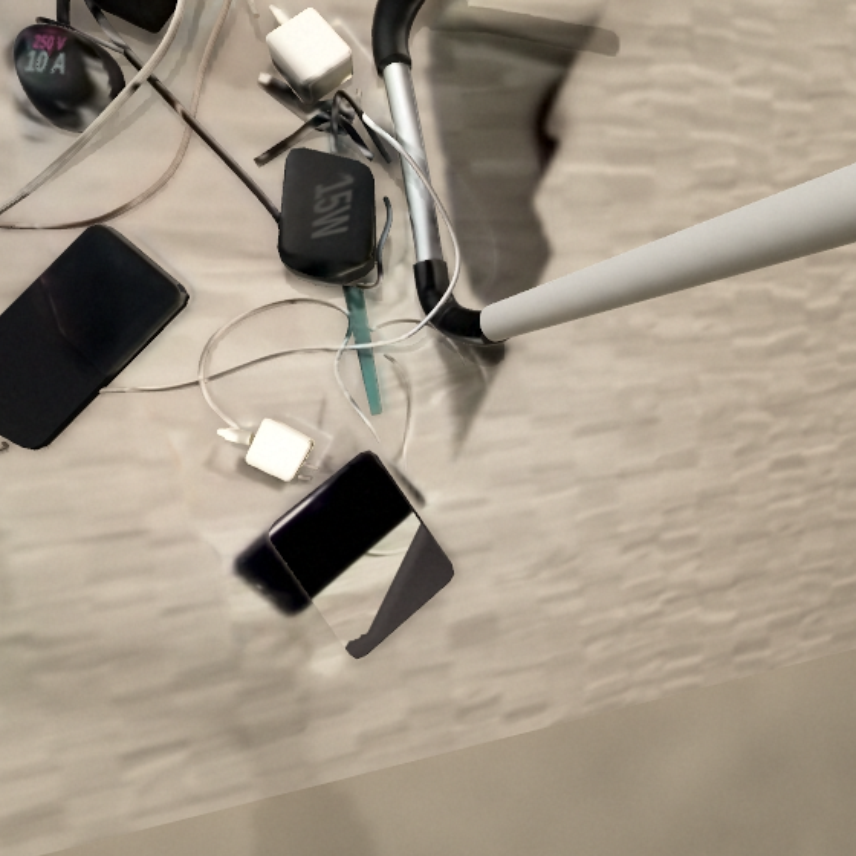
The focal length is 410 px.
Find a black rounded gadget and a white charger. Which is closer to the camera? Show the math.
Black rounded gadget: pixel (52, 54), depth ≈ 27.5 cm
White charger: pixel (297, 49), depth ≈ 30.6 cm
Comparison: 27.5 < 30.6
Closer to the camera: black rounded gadget
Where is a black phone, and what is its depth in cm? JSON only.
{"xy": [22, 375], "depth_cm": 30.2}
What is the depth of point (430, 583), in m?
0.381
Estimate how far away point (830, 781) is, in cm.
54.4
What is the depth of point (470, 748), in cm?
42.5
